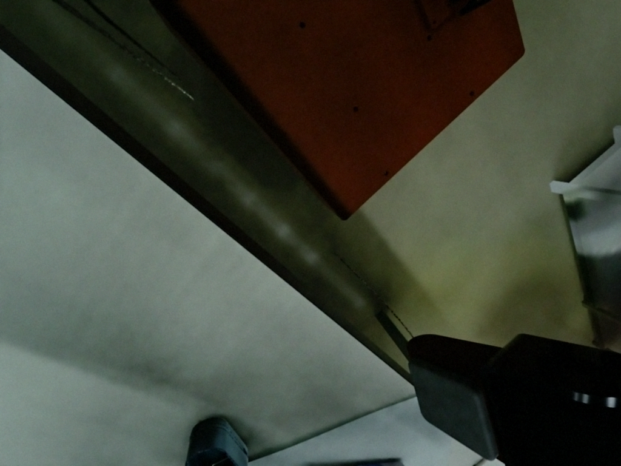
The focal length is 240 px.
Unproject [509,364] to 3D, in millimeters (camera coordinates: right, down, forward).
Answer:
(51, 34, 62)

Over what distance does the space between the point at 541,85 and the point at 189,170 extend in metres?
1.448

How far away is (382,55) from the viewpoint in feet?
1.716

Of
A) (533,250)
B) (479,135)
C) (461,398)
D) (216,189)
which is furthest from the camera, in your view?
(533,250)

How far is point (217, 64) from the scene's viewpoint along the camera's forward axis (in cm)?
45.4

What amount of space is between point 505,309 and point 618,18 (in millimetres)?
1478

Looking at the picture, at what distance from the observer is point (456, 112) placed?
61.8 centimetres

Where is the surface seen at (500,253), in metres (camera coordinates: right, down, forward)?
(1.052, 0.112, 1.343)

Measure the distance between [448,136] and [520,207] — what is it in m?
0.640

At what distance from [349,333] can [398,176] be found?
0.925 m

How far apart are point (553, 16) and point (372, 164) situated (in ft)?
3.470

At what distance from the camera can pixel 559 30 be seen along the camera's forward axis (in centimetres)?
95.0

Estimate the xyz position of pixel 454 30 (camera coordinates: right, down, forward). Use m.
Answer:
(0.323, -0.453, 0.543)

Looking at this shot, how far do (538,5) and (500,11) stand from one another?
62.1 cm

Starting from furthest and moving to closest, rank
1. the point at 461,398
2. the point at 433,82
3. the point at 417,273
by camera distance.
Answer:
the point at 417,273 > the point at 433,82 > the point at 461,398

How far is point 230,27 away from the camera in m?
0.440

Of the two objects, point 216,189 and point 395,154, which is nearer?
point 395,154

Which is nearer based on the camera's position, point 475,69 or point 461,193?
point 475,69

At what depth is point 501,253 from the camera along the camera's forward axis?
134.5cm

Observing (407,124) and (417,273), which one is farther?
(417,273)

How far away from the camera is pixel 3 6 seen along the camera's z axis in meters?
0.568

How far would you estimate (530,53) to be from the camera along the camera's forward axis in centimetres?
95.3

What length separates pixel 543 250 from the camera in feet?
4.699
